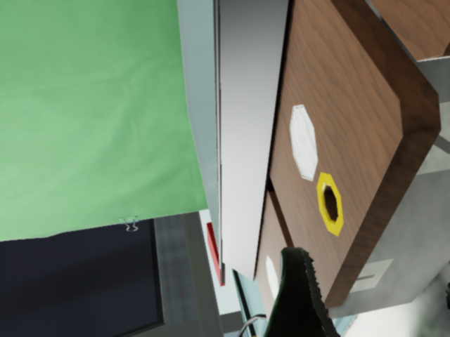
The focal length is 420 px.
How far must the arm move sideways so the gripper is aligned with the grey box at (220, 82)?
Left 1.7in.
Relative to the gripper, how far over to the left or right is the surface at (214, 8)?
Left 1.8in.
how far is the surface at (389, 59) away from the gripper tips
2.3in.
How far does the hand need to go straight ahead to be even with the grey box at (220, 82)?
4.0in.
fingertips—the surface at (448, 232) distance?
5.9in.
As viewed from the wrist camera, by how much is the grey box at (220, 82) above or below the gripper's line?
Up 1.5in.
remaining end effector advance to the surface at (214, 8)?
3.3in.
